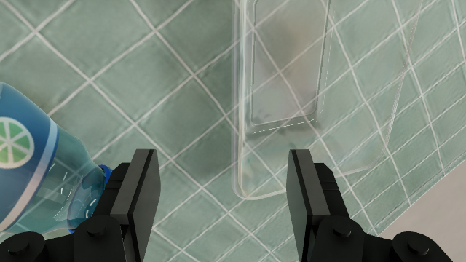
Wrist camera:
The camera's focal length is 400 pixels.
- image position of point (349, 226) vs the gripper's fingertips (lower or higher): lower
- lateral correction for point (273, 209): right
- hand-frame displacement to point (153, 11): left by 0.040 m, then up by 0.034 m, then forward by 0.105 m
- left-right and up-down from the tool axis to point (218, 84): left by 0.006 m, then down by 0.017 m
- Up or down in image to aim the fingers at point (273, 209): down
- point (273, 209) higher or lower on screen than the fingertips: lower
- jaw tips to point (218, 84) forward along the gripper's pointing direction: 0.120 m
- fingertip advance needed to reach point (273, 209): 0.139 m
